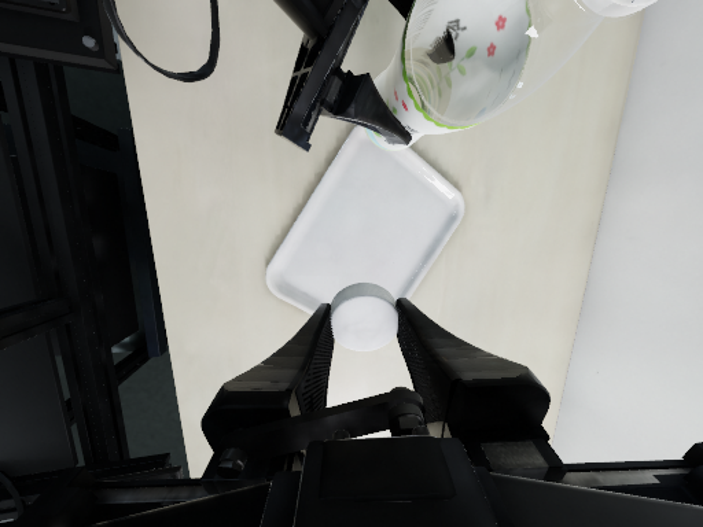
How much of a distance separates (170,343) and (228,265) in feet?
0.419

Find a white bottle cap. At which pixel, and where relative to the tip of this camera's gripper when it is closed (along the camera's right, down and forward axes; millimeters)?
(364, 312), offset (0, -3, -10)

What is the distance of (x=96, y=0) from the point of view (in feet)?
0.615

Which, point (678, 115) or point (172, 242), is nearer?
point (172, 242)

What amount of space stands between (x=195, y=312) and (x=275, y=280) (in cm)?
11.0

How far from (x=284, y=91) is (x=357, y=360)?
0.377 m

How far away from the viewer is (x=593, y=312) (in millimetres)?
394

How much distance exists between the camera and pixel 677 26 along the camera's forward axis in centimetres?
29.7

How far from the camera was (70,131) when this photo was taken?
25.1 centimetres

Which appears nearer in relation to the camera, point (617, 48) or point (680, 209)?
point (680, 209)

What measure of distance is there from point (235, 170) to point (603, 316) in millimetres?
642

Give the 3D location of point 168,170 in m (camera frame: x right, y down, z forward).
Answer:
(-0.209, -0.106, 0.241)

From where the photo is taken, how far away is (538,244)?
36.4 cm

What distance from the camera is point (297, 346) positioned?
0.262 ft

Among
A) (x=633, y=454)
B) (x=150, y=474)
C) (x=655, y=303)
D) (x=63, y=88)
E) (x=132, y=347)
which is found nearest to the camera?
(x=63, y=88)

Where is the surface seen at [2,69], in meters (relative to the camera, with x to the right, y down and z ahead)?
(-0.353, -0.196, 0.214)

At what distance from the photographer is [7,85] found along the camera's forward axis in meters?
0.216

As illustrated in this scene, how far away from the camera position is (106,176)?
1.514ft
